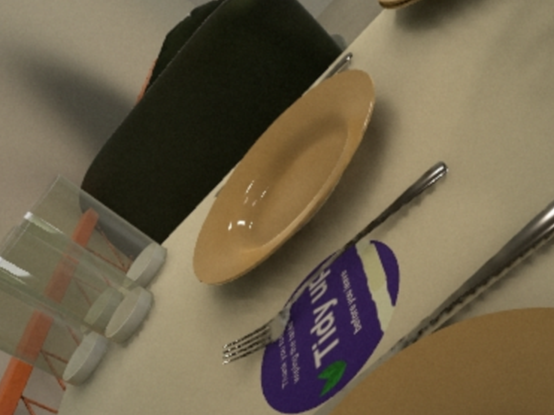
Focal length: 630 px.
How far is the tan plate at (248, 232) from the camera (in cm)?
51.6
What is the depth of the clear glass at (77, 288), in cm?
65.0
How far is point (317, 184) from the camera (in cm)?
51.5
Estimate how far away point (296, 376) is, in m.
0.376
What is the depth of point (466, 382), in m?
0.243
